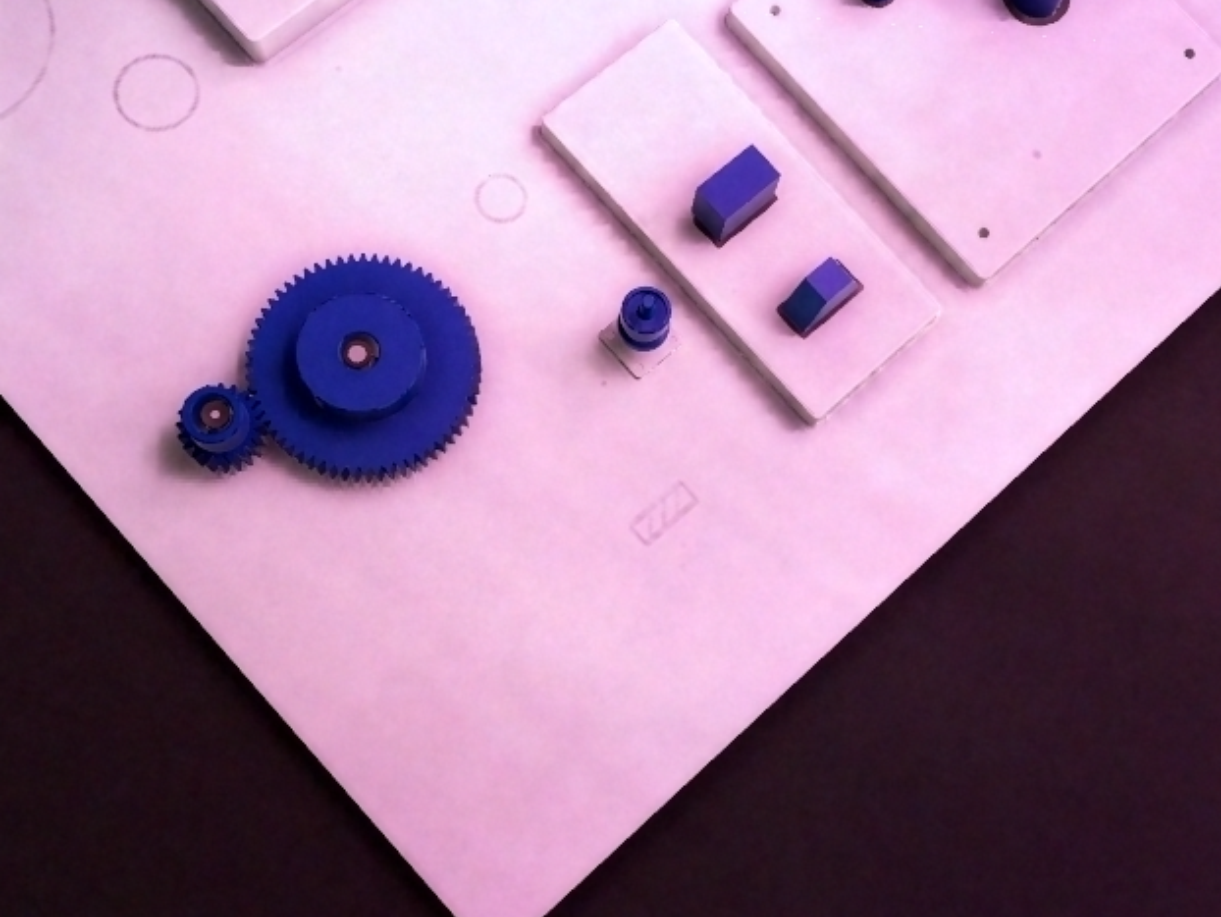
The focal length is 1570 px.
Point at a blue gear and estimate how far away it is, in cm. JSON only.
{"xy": [242, 407], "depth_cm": 40.6}
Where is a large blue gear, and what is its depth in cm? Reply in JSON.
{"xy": [318, 323], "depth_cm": 41.2}
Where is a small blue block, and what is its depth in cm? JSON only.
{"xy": [831, 283], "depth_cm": 42.8}
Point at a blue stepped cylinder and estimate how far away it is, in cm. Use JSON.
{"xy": [648, 319], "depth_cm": 41.9}
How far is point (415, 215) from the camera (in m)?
0.443
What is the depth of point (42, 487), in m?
0.421
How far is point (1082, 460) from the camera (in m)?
0.460
